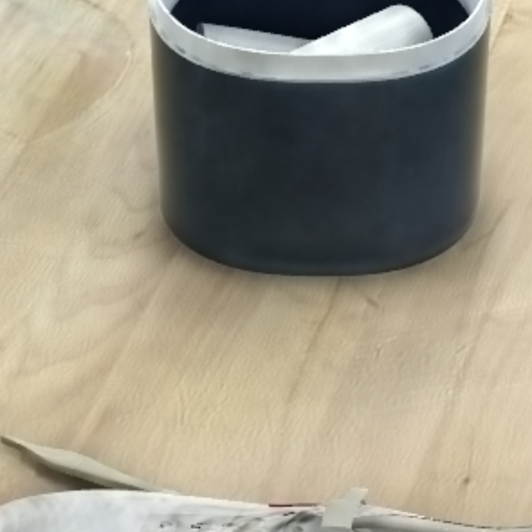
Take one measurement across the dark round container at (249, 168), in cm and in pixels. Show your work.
True size ~ 12.8 cm
Opposite edges: (155, 147), (482, 145)
Size in the image = sqrt((482 - 155)**2 + (147 - 145)**2) = 327 px
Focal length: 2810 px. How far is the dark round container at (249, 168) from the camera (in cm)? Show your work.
Depth = focal length * true size / size in the image = 2810 * 12.8 / 327 = 110.0 cm
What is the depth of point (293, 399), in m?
1.05
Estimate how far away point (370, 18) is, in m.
1.13
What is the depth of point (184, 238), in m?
1.12
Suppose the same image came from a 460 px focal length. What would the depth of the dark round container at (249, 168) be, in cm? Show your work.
Depth = focal length * true size / size in the image = 460 * 12.8 / 327 = 18.0 cm
